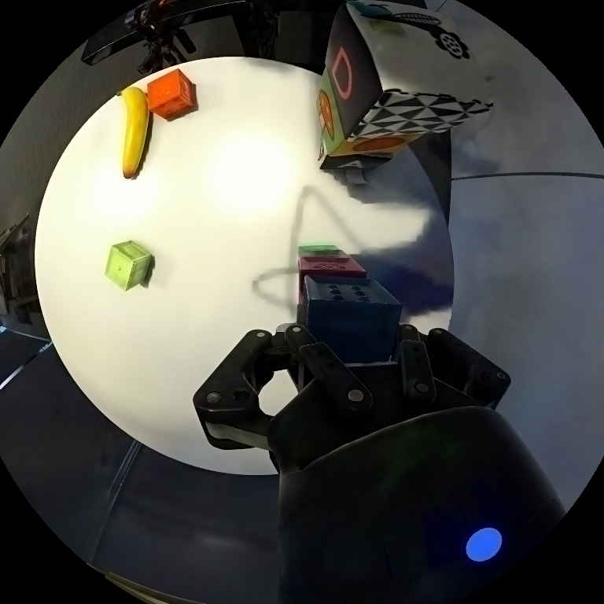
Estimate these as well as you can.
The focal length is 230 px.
From where this photo was taken, how far away is the lime green cube at 121,267? Measure in cm.
Answer: 27.8 centimetres.
Tell me the distance from the camera to the black-and-white toy cube at 418,77. Measure in cm.
Answer: 6.6 centimetres.
Judging from the image, how far is the red-orange cube at 178,87 from the yellow banana at 134,112? Measure in cm.
Answer: 8.9 centimetres.
How far away from the viewer does the red-orange cube at 178,87 sit? Measure in cm.
Answer: 18.6 centimetres.
distance camera the yellow banana at 134,112
Measure in cm.
Answer: 20.3 centimetres.
Is pixel 230,107 more in the foreground than pixel 454,208? Reply YES or NO.
Answer: YES.
